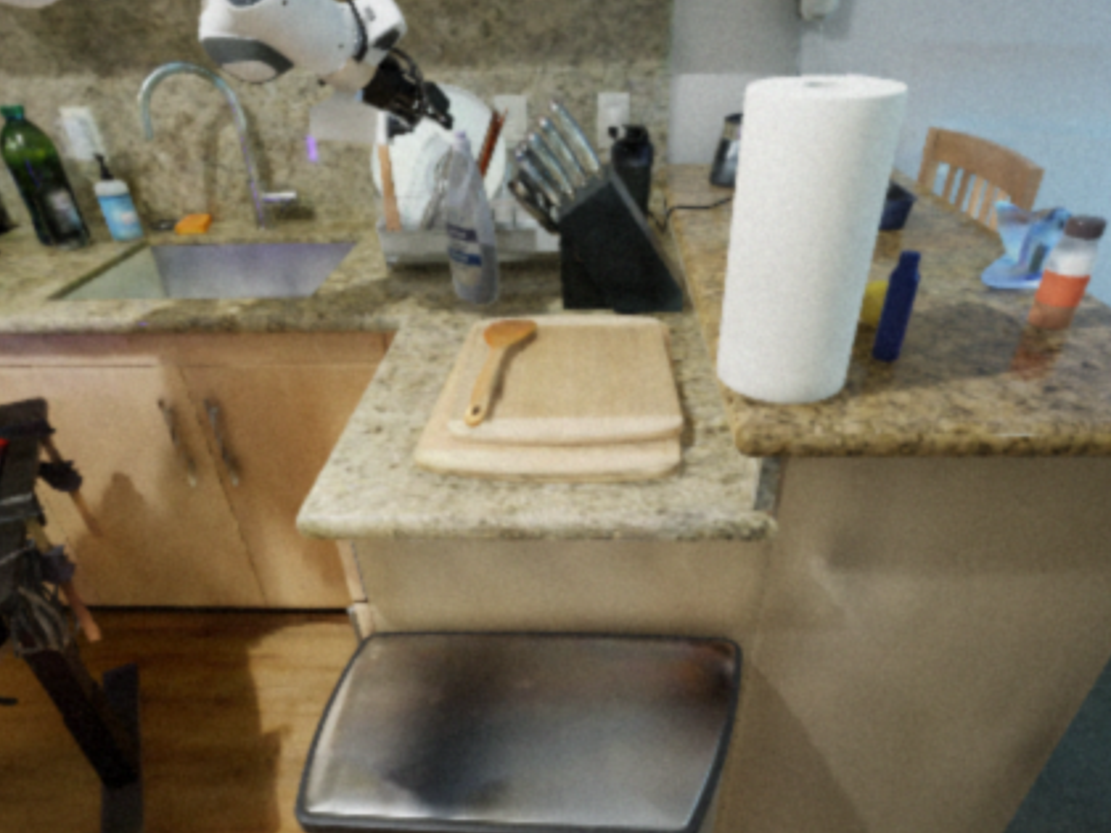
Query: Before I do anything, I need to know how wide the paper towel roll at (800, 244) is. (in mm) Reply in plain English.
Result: 129 mm, roughly.
